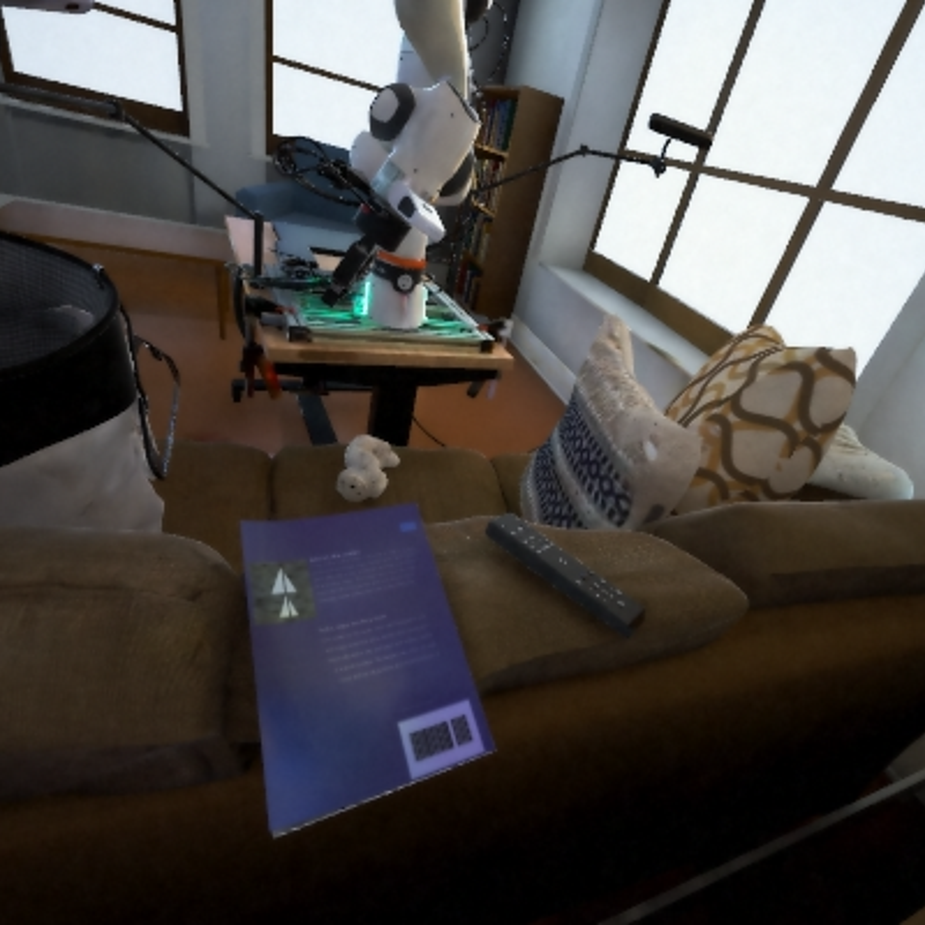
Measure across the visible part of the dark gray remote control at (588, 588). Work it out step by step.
True span ≈ 18.0 cm
Edge pixels: (493, 520), (640, 626)
Span in pixels = √((640 − 493)² + (626 − 520)²) = 181 px
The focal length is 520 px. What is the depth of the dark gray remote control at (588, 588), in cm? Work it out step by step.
Depth = focal length × true span / span in pixels = 520 × 18.0 / 181 = 51.7 cm
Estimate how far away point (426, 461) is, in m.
1.309
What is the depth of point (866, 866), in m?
1.214
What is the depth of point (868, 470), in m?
1.135
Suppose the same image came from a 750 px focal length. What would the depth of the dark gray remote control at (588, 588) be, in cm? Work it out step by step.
Depth = focal length × true span / span in pixels = 750 × 18.0 / 181 = 74.6 cm
